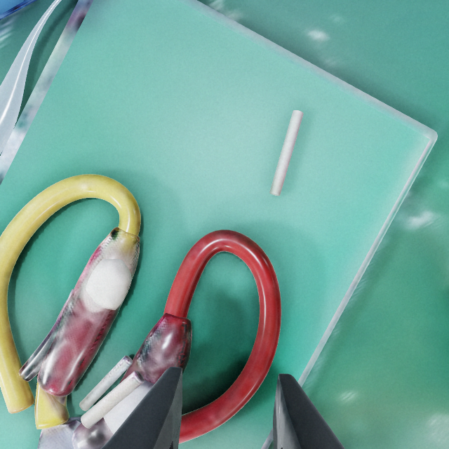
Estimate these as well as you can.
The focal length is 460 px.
How far is the point at 426,158 laterally from where the fingertips are? [inches] No need to be exact. Return JSON. Positive means right.
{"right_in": 3}

Across and up/down, how far is the translucent strip from where the TCP is pointing? [inches] No need to be exact. Return JSON. Count right and up as positive.
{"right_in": -4, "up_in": 2}

Left or right: which way must the jaws travel to line up with the short stick at 297,114? Return JSON.
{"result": "right"}

Up or down in my own frame, to aim at the short stick at 297,114? Return JSON.
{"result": "up"}

Would the gripper still be short of the translucent strip after advancing 10 inches in the direction it points? Return JSON.
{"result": false}

If the end effector should aim straight at the point at 112,156, what in-plane move is needed? [inches] No need to be exact. Return JSON. Positive means right and up.
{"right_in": -2, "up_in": 1}

Question for the scene: gripper goes 7 inches ahead in its facing direction — is the short stick at 297,114 still beyond it? Return JSON.
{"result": false}

How far forward of the tool tip is the point at 426,158, along the tool axis? [inches] No need to be exact. Return JSON.
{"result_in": 5}

